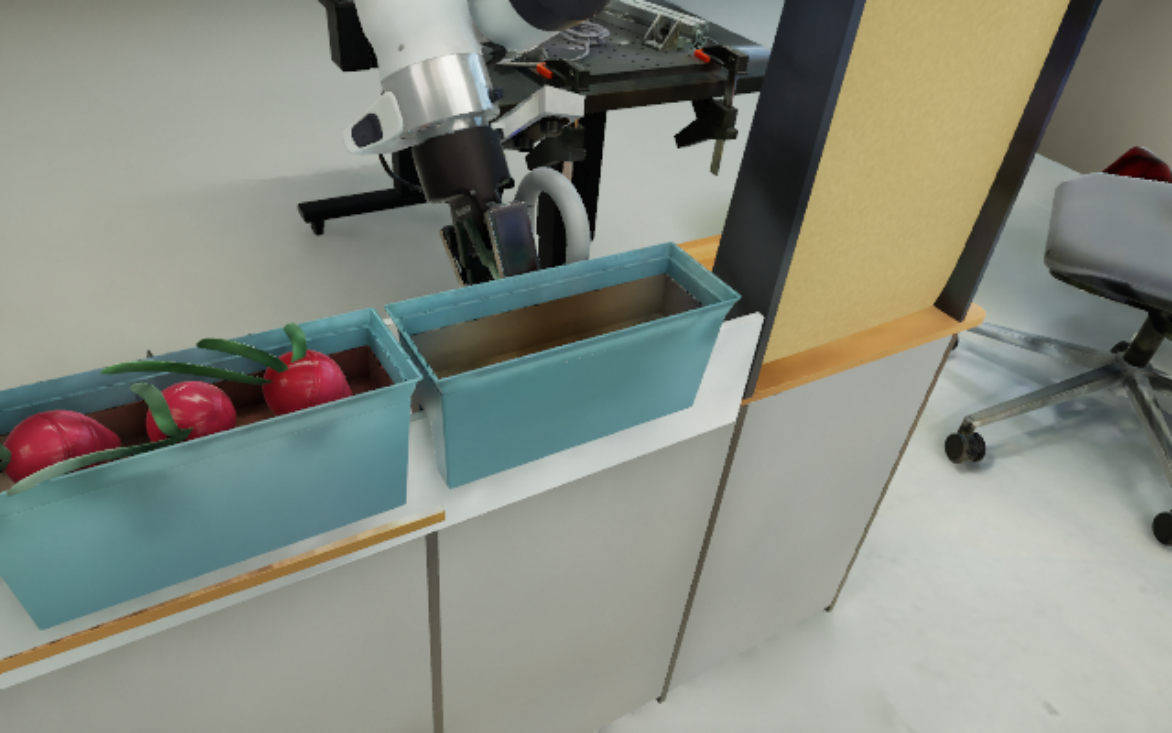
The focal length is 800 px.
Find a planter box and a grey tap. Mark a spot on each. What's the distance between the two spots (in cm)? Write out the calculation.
Planter box: at (629, 332), depth ≈ 59.4 cm
Grey tap: at (550, 176), depth ≈ 66.9 cm
Offset across the image ≈ 14.6 cm
Depth offset = 66.9 − 59.4 = 7.5 cm
Distance = √(offset across the image² + depth offset²) = √(14.6² + 7.5²) = 16.4 cm
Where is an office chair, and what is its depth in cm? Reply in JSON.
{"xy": [1117, 244], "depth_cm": 159.1}
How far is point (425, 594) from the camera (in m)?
0.720
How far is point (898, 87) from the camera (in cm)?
70.7
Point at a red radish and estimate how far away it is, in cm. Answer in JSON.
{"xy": [207, 405], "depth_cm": 48.9}
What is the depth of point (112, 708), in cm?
60.0
